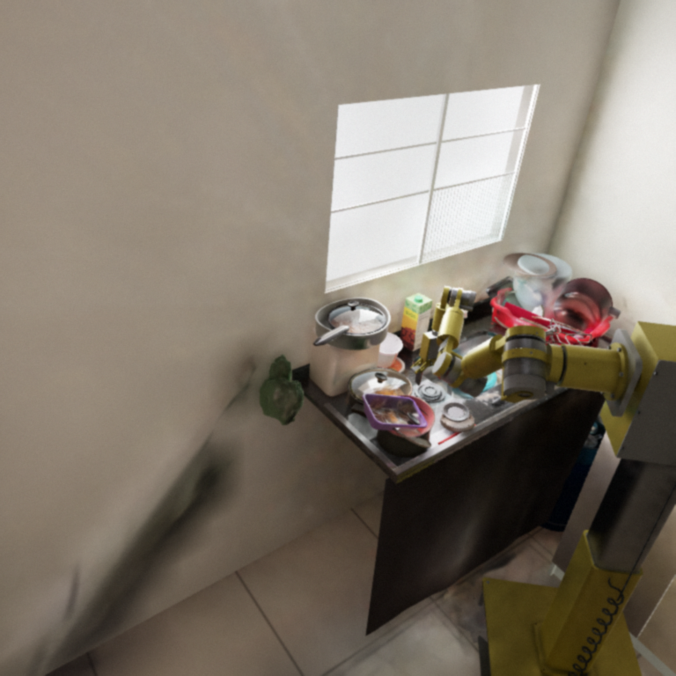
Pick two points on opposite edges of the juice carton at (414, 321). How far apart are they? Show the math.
Real size ≈ 10.2 cm
Edge pixels: (402, 319), (428, 324)
Apparent size = √((428 − 402)² + (324 − 319)²) = 26 px
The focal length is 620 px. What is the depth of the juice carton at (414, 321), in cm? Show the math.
Distance from the camera = focal length × real size ÷ apparent size = 620 × 10.2 ÷ 26 = 243.2 cm
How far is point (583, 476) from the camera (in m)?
2.683
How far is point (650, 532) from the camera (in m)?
1.614
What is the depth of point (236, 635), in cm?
233.9
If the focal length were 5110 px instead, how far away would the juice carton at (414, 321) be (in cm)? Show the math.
Distance from the camera = focal length × real size ÷ apparent size = 5110 × 10.2 ÷ 26 = 2004.7 cm
